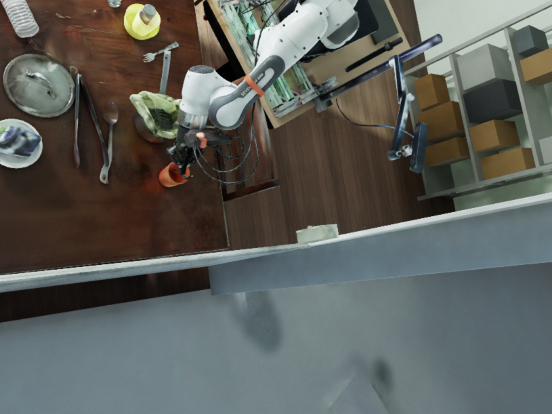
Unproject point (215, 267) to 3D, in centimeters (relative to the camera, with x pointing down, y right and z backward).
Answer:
(30.7, -30.8, -247.8)

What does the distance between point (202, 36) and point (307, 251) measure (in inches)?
61.41

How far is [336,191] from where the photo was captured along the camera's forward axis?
3.255m

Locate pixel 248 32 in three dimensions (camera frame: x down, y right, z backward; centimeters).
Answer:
(-70.7, -11.3, -196.3)

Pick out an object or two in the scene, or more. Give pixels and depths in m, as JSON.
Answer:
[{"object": "small pack", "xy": [9, 140], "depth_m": 1.294}, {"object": "gray utensil", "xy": [110, 108], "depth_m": 1.551}, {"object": "clear water bottle", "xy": [15, 5], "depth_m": 1.372}, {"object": "silver pot lid", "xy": [24, 81], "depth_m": 1.399}]

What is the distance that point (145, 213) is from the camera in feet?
5.119

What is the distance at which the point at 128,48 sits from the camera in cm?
163.5

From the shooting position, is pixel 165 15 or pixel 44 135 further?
pixel 165 15

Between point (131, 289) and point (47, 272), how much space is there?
106.7cm

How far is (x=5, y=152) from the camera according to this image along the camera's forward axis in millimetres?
1309

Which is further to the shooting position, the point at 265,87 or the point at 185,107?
the point at 185,107

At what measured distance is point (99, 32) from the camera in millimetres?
1583

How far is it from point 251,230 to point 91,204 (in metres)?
1.373

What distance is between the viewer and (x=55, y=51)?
4.858 ft

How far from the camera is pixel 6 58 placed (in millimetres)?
1389

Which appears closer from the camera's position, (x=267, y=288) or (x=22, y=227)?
(x=22, y=227)

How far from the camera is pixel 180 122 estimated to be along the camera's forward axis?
4.744 feet

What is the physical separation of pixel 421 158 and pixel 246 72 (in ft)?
2.665
